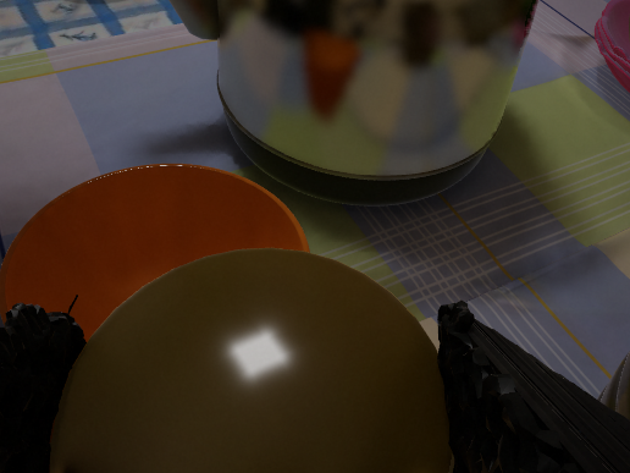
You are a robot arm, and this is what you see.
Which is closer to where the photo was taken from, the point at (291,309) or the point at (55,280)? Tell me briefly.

The point at (291,309).

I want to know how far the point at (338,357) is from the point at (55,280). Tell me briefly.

Close to 0.307 m.

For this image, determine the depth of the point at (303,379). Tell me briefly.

0.079 m, roughly.

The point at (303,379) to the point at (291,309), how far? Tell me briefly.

Best guess: 0.010 m.

